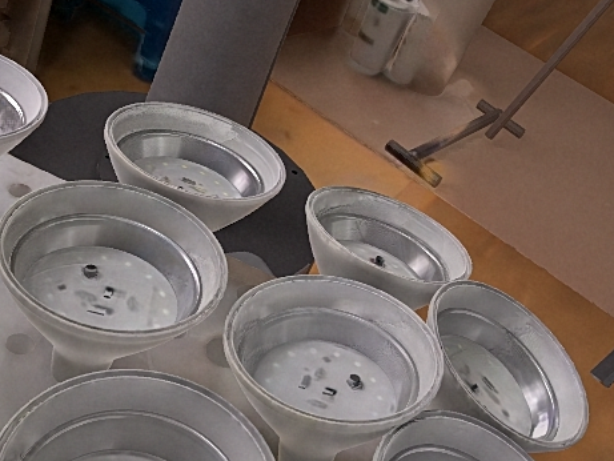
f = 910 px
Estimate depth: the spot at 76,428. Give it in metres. roughly 0.425 m
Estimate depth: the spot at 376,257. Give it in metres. roughly 0.636 m
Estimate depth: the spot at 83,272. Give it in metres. roughly 0.523 m
